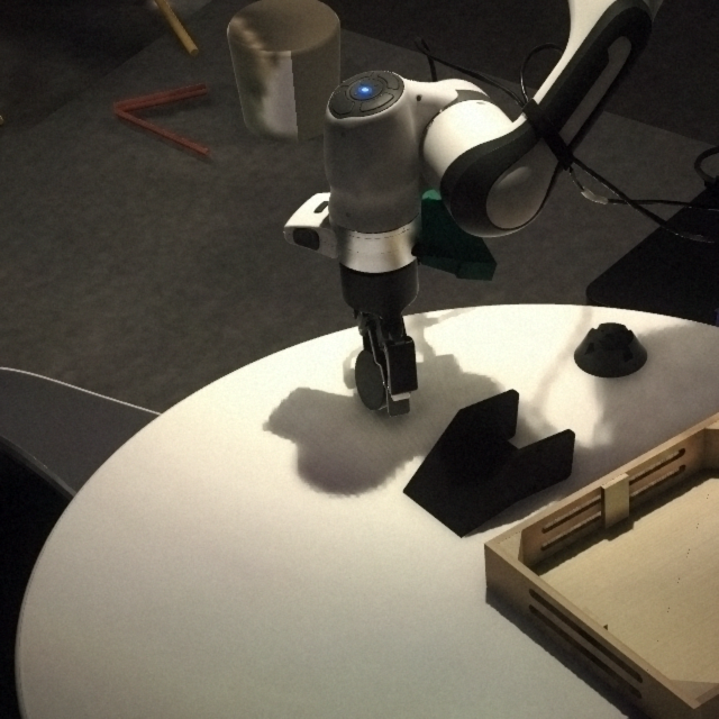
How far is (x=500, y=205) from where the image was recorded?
8.246 feet

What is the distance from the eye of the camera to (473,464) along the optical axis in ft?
8.567

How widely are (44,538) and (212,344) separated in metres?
1.884

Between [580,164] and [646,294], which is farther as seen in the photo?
[646,294]

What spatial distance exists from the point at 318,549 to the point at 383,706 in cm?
22.0

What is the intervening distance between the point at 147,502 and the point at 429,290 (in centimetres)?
211.8

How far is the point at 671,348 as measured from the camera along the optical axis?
280.1 centimetres

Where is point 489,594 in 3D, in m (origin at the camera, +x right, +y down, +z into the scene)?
(0.118, 0.215, 2.525)

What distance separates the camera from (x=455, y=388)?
2773 mm

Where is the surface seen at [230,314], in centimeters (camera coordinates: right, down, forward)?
(-22.0, -7.8, 472.3)

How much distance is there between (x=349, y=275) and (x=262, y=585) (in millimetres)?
311

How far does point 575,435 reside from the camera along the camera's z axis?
2701 millimetres

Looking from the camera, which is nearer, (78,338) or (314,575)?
(314,575)

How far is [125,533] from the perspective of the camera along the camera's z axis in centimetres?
262.9

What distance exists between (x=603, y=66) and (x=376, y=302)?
0.323 m

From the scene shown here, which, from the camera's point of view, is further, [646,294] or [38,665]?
[646,294]

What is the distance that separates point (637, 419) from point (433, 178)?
340 mm

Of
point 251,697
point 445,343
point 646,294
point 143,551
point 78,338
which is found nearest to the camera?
point 251,697

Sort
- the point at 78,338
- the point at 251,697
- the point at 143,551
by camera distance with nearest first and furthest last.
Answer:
1. the point at 251,697
2. the point at 143,551
3. the point at 78,338

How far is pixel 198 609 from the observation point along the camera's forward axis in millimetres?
2536

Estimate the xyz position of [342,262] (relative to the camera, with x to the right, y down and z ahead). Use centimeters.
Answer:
(-1.7, -9.2, 262.7)

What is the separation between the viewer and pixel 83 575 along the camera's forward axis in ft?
8.476

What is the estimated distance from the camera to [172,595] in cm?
255.3
